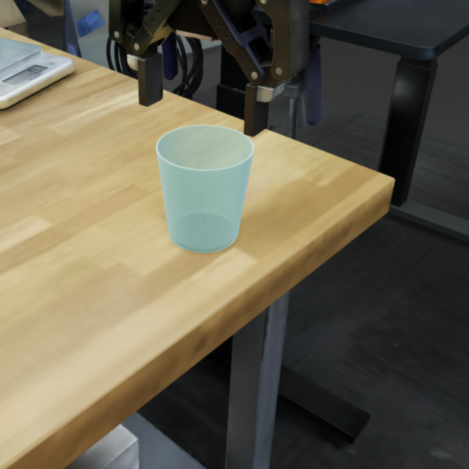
I'd like to know the width of the teal cup @ 197,178.

~66 mm

How much does the teal cup @ 197,178 measure along its longest side?

~105 mm

I'd like to know which is nearer the camera: the scale or the teal cup @ 197,178.

The teal cup

